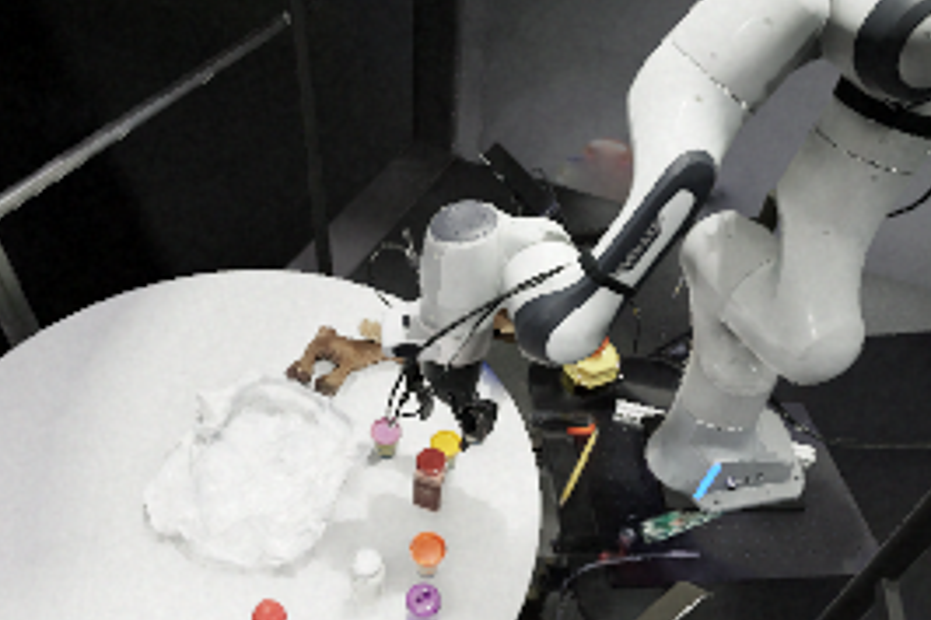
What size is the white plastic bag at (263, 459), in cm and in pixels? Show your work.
Actual size ≈ 32.2 cm
Edge pixels: (206, 567), (303, 385)
Apparent size = √((303 − 206)² + (567 − 385)²) = 206 px
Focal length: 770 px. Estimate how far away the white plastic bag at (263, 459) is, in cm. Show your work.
Distance from the camera = focal length × actual size / apparent size = 770 × 32.2 / 206 = 120.4 cm
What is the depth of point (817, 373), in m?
0.835
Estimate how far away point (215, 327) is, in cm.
142.7
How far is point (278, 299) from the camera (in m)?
1.483
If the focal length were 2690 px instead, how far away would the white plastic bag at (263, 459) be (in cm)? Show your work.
Distance from the camera = focal length × actual size / apparent size = 2690 × 32.2 / 206 = 420.5 cm
